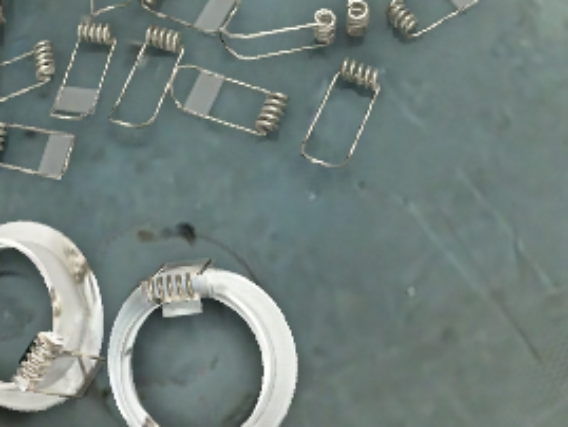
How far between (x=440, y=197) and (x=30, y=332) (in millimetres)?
142

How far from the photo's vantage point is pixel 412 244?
0.622 feet

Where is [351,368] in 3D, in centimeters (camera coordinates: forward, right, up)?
(18.2, 2.0, -4.7)

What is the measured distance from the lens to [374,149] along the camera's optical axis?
19.8cm

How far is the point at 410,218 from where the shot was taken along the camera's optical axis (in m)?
0.192

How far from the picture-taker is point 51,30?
221 mm

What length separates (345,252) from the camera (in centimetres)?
19.1

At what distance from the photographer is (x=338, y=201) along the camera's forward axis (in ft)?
0.639

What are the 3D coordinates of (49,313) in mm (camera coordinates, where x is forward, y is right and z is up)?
(194, -78, -33)

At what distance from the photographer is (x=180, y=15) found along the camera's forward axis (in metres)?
0.217

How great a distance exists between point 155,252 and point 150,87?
2.27 inches

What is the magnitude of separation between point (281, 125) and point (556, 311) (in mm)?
107

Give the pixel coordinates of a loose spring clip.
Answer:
(79,100)

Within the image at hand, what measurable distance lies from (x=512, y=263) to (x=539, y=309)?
0.68 inches

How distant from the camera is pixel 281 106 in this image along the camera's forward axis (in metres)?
0.198
